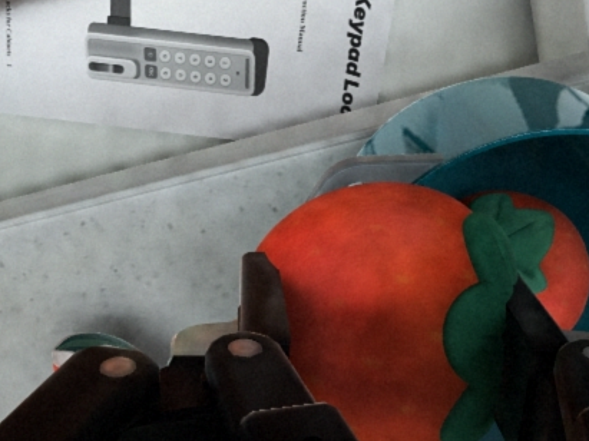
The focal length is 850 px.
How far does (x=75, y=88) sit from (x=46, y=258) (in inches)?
6.41

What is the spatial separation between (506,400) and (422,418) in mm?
15

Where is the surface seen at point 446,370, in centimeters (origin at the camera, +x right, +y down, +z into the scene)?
(2.5, 2.5, 14.5)

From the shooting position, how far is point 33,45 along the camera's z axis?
17.52 inches

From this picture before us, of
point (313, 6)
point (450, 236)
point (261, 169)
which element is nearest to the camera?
point (450, 236)

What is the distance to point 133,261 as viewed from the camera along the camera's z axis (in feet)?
1.04

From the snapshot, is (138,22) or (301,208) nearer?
(301,208)

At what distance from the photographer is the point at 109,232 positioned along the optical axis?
0.31 meters

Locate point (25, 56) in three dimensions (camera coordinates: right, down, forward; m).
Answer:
(-0.143, -0.087, 0.447)

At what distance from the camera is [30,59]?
0.45 m

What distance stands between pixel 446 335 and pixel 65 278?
21.0 cm

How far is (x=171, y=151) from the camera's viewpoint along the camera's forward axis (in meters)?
0.47

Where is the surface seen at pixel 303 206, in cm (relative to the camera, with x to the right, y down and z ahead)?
(0.2, -0.3, 16.7)

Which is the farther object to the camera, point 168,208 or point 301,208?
point 168,208

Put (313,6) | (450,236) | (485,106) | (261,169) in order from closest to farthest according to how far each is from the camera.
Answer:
(450,236) < (485,106) < (261,169) < (313,6)

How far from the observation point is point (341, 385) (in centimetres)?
14.7

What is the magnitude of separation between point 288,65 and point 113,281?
0.583 feet

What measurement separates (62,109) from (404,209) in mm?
342

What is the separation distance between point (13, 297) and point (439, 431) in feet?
0.72

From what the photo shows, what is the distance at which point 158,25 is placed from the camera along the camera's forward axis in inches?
17.36

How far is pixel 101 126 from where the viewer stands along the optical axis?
18.23 inches

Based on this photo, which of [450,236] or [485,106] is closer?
[450,236]

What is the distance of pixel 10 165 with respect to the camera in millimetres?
472
